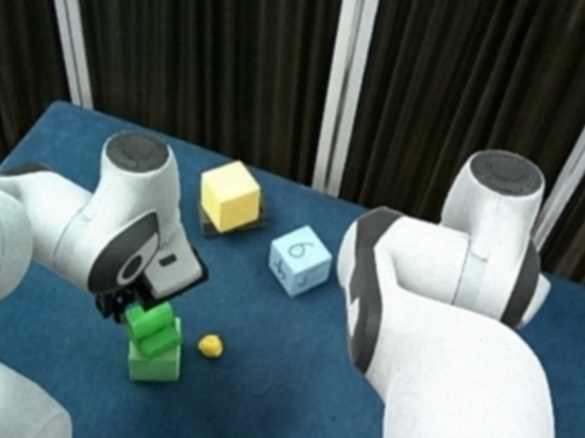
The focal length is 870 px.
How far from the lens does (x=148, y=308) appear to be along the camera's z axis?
3.429 feet

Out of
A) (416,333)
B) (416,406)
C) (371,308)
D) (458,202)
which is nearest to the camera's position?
(416,406)

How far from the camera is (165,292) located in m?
1.022

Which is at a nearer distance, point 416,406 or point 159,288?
point 416,406

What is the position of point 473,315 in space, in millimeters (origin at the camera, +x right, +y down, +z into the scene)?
(130, 70, 636)

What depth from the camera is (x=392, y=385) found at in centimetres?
59.3

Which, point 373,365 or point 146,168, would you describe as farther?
point 146,168

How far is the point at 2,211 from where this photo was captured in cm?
69.8

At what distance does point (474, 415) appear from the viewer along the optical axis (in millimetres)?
504

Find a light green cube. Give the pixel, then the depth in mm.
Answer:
[159, 371], 1277 mm

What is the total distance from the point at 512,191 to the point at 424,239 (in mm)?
92

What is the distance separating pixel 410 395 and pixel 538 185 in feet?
1.151

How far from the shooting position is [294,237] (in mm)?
1393

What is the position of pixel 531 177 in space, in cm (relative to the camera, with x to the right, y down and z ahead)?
(22.3, -3.9, 82.8)

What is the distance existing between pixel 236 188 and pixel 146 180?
0.469m

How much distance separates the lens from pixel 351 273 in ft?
2.563

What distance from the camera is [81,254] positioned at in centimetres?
90.3

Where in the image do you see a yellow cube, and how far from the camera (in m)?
(222,187), 1.385 m

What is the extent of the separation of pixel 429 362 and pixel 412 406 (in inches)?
1.64
